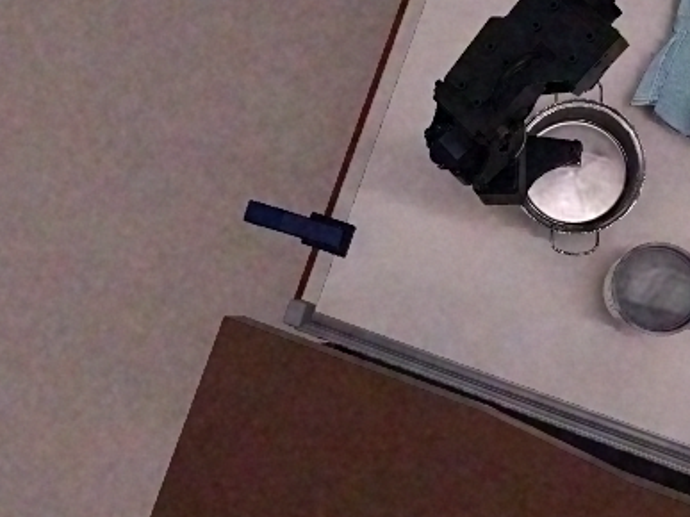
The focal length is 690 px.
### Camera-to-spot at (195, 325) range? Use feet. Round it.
approximately 5 feet

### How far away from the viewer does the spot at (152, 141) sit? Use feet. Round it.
approximately 5 feet

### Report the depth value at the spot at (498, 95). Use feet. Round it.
approximately 1 foot

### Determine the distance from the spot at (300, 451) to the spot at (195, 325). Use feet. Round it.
approximately 3 feet

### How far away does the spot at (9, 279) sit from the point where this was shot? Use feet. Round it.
approximately 5 feet

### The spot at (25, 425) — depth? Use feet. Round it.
approximately 5 feet

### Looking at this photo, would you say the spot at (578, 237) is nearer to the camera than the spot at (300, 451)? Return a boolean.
false

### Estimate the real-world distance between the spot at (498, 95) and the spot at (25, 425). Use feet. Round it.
approximately 5 feet

